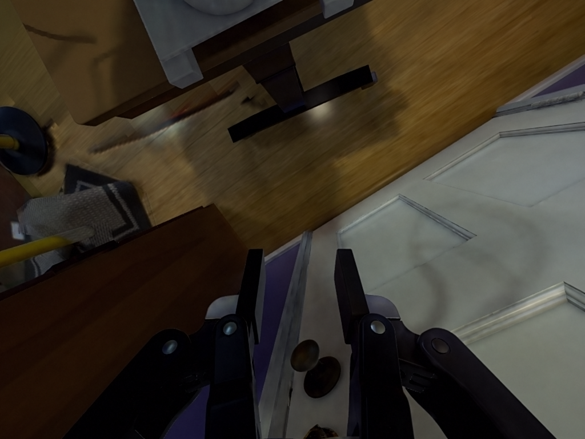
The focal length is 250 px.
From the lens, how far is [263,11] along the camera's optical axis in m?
0.333

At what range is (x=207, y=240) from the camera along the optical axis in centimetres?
107.7

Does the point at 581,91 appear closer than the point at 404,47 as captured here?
Yes

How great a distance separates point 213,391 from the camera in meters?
0.068

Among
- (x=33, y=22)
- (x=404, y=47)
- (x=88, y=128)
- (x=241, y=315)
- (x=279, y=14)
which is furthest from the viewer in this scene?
(x=88, y=128)

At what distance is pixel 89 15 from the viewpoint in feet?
1.181

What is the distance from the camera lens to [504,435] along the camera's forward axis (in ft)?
0.203

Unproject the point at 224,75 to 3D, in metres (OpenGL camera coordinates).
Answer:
(-0.310, 0.656, -1.151)

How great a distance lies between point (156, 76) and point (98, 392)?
0.587 m

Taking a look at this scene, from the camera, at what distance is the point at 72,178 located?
1.344m

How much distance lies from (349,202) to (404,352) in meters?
1.177

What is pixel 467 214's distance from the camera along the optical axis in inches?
21.71

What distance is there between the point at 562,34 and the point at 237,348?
1569 millimetres

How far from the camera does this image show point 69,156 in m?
1.343

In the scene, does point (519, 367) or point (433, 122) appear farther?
point (433, 122)

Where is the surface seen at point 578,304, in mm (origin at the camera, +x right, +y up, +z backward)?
(318, -94, -281)

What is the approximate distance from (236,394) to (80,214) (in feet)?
5.589
